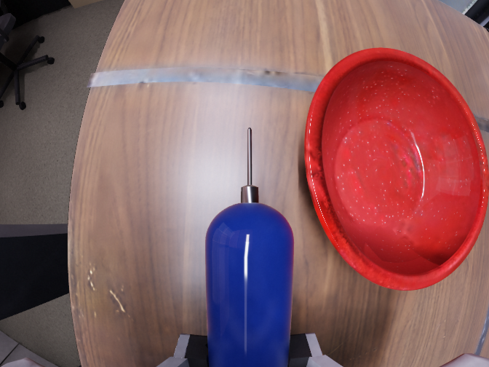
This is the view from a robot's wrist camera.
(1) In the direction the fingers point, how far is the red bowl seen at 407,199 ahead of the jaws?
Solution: 3.0 inches
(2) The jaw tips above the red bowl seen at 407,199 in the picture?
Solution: no
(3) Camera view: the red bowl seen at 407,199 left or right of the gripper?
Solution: right
